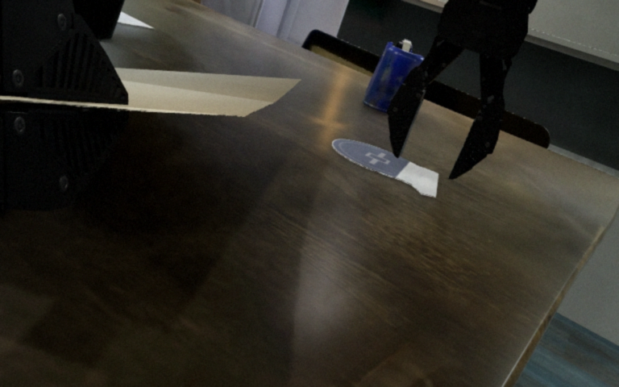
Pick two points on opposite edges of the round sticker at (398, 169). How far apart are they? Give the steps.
Physical size ≈ 12.7 cm
Endpoints: (333, 141), (436, 186)
Size in the image = √((436 - 333)² + (186 - 141)²) = 112 px
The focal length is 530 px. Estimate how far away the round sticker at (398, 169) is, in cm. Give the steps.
Depth = focal length · physical size / size in the image = 530 · 12.7 / 112 = 60.1 cm
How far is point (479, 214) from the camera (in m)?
0.525
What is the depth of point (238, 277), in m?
0.280
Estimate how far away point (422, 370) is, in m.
0.256
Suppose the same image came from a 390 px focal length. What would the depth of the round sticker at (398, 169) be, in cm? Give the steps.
Depth = focal length · physical size / size in the image = 390 · 12.7 / 112 = 44.2 cm
